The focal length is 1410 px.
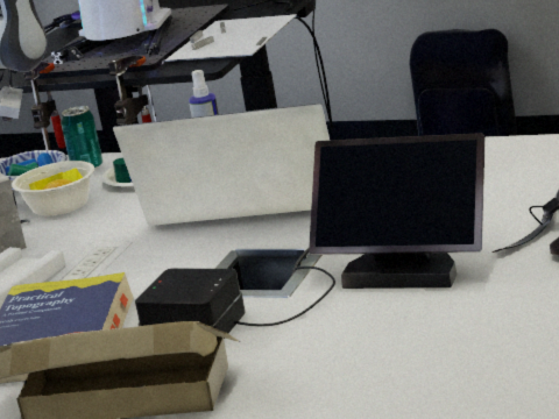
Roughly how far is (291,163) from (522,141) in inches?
18.97

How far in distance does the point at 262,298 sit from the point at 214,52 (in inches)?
35.12

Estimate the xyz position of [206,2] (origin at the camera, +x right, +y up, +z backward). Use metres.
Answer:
(-0.173, 0.492, -3.346)

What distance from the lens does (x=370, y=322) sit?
1950mm

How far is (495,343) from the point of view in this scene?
72.29 inches

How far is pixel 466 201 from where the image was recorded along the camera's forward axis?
201.2cm

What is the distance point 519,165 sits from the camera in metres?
2.424

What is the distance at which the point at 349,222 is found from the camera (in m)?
2.065

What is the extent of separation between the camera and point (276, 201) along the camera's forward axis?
92.89 inches

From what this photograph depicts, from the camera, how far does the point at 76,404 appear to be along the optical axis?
1.806 metres

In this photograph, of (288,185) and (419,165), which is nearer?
(419,165)

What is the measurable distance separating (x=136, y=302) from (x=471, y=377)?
1.613 ft

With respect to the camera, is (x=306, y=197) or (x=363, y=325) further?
(x=306, y=197)

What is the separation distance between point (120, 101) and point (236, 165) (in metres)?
0.575

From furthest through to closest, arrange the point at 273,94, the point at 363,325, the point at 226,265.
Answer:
the point at 273,94, the point at 226,265, the point at 363,325

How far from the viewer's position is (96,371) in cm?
192.0

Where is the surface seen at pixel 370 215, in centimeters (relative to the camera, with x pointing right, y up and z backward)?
(13.3, -0.9, -205.6)
